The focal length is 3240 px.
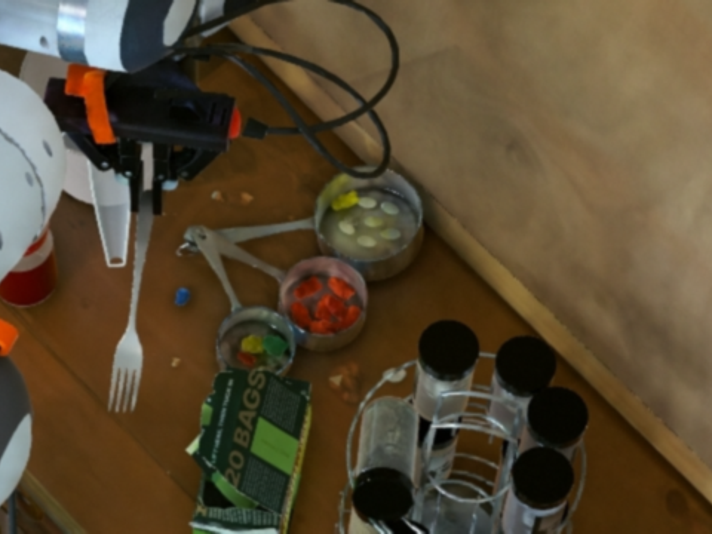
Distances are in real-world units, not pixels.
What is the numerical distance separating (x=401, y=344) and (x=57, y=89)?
18.01 inches

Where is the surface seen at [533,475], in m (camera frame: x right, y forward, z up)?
(0.127, 2.322, -0.149)

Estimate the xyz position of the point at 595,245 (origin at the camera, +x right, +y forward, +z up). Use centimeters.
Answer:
(18.2, 246.2, 1.6)

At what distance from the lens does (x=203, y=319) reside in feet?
8.602

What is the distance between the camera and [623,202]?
2.387 meters

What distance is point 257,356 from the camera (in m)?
2.607

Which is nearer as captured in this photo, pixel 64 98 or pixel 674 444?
pixel 64 98

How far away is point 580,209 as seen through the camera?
2446 mm

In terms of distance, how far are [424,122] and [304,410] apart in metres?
0.251

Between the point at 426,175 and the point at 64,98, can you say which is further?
the point at 426,175

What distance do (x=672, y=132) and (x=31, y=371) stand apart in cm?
60.6

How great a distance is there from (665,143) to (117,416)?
543mm

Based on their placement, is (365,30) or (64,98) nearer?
(64,98)

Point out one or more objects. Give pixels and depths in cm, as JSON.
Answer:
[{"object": "measuring cup", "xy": [390, 186], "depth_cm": 266.6}, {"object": "green tea box", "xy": [244, 407], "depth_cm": 245.4}, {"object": "spice jar", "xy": [393, 420], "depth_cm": 238.2}, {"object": "wire spice rack", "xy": [444, 508], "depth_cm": 255.2}, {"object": "fork", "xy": [128, 346], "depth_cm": 244.6}]

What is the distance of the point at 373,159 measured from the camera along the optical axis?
2674 mm

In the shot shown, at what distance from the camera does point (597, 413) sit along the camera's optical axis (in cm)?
260.4

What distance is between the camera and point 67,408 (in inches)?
101.65

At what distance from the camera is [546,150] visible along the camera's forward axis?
2.431 meters
